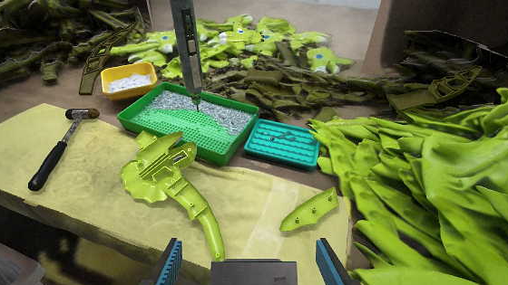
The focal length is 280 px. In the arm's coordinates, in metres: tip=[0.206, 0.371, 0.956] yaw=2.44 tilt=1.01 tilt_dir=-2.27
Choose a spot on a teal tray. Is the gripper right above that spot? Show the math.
Teal tray: at (304, 152)
Spot straight below the gripper: below the image
Gap right in the image ≈ 0.104 m
Gap up in the image ≈ 0.264 m
Image right, in the arm's axes = (cos(yaw), sin(yaw)) = (cos(2.44), sin(2.44)) = (-0.764, 0.645)
Image up, in the arm's axes = (-sin(yaw), cos(yaw)) = (-0.645, -0.764)
Move = gap right × image right + gap up × image up = 0.104 × (-0.764, 0.645) + 0.264 × (-0.645, -0.764) = (-0.250, -0.135) m
Target = tip + move = (0.206, 0.371) + (-0.250, -0.135) = (-0.044, 0.236) m
Length of the move = √((-0.250)² + (-0.135)²) = 0.284 m
Lined up (within 0.02 m)? 0.284 ≥ 0.02, so no
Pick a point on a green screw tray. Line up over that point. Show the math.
Green screw tray: at (208, 136)
Spot straight below the gripper: below the image
Gap right in the image ≈ -0.074 m
Gap up in the image ≈ 0.309 m
Image right, in the arm's axes = (cos(yaw), sin(yaw)) = (cos(2.44), sin(2.44)) = (-0.764, 0.645)
Image up, in the arm's axes = (-sin(yaw), cos(yaw)) = (-0.645, -0.764)
Move = gap right × image right + gap up × image up = -0.074 × (-0.764, 0.645) + 0.309 × (-0.645, -0.764) = (-0.143, -0.284) m
Target = tip + move = (0.206, 0.371) + (-0.143, -0.284) = (0.063, 0.087) m
Length of the move = √((-0.143)² + (-0.284)²) = 0.318 m
Already lined up (within 0.02 m)? 0.318 ≥ 0.02, so no
